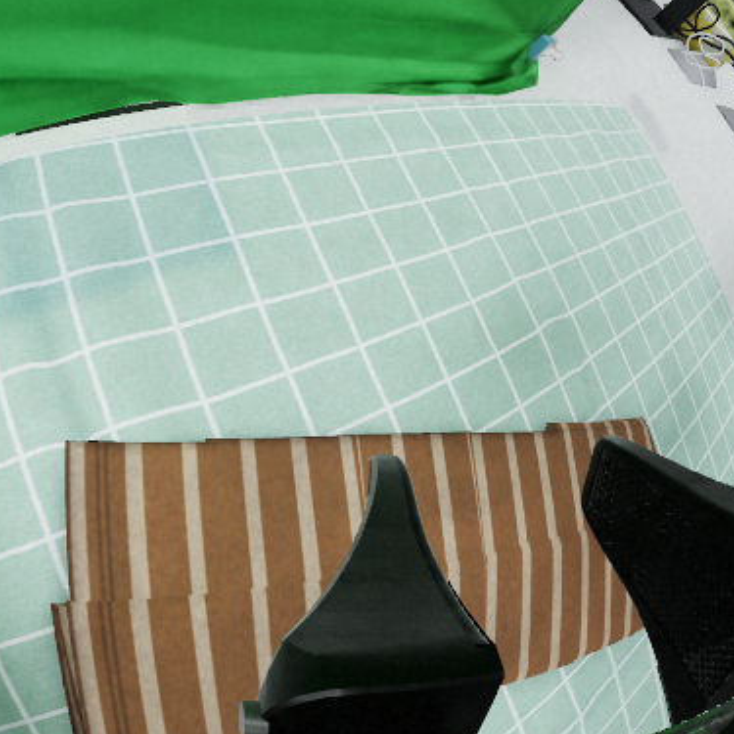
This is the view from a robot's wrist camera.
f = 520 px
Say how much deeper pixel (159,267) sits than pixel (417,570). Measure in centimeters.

17.4 centimeters

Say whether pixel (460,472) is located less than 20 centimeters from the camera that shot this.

no

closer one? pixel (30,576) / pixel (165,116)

pixel (30,576)

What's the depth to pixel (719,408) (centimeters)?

48.3 centimeters

